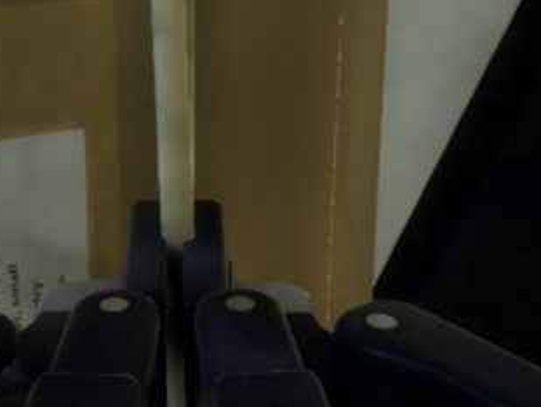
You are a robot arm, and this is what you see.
Question: distance from camera to the point at (359, 47)?
A) 13 cm B) 38 cm C) 66 cm D) 22 cm
Answer: D) 22 cm

Question: Find the distance between the point at (150, 333) and the camera.
A) 6 cm B) 12 cm C) 26 cm
Answer: B) 12 cm

Question: Give me the depth of the point at (263, 393).
A) 89 cm B) 10 cm C) 43 cm D) 21 cm
Answer: B) 10 cm

